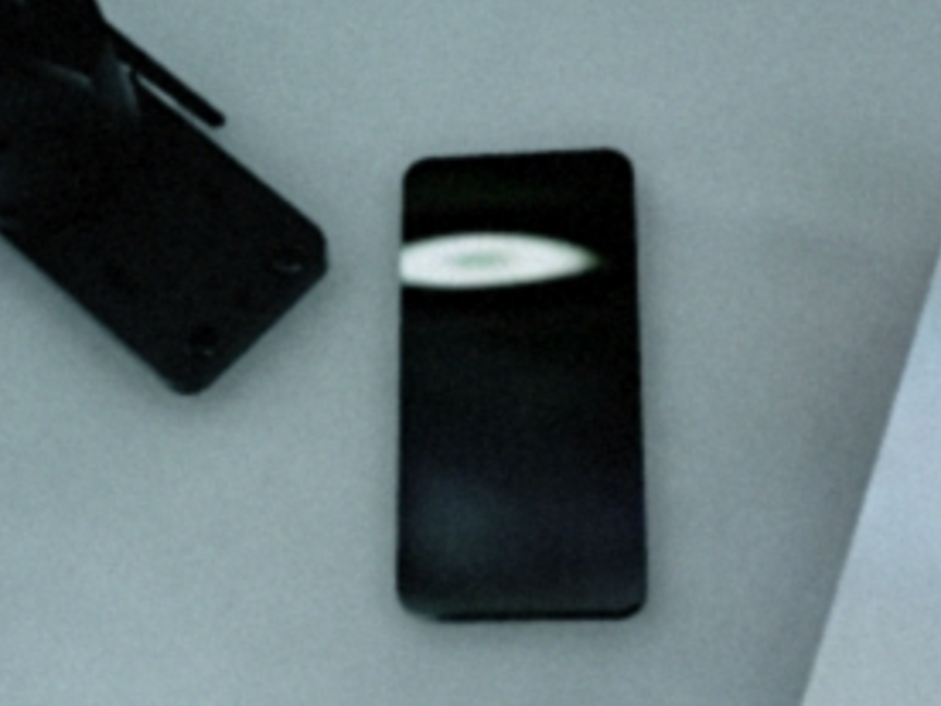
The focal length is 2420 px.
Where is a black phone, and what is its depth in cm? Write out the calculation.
Pixel: (513, 376)
Edges: (398, 385), (640, 385)
Size in pixels = 640 - 398 = 242 px
Real size ~ 7.4 cm
Depth = focal length * real size / size in pixels = 2420 * 7.4 / 242 = 74.0 cm
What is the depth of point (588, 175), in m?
0.766
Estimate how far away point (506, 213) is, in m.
0.765
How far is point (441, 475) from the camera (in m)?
0.730
